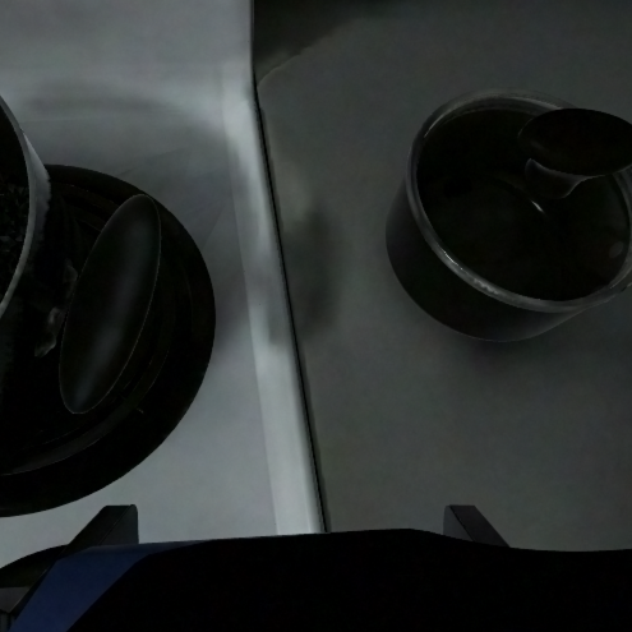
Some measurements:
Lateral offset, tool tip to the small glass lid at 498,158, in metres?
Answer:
Right: 0.112 metres.
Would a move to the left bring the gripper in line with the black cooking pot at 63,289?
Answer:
Yes.
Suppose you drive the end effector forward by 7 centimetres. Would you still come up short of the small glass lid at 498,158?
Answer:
Yes.
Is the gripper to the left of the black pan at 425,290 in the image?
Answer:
Yes.
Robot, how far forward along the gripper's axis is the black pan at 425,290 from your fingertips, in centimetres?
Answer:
18.7 centimetres.
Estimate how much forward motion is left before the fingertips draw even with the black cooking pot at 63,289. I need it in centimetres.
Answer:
10.0 centimetres.
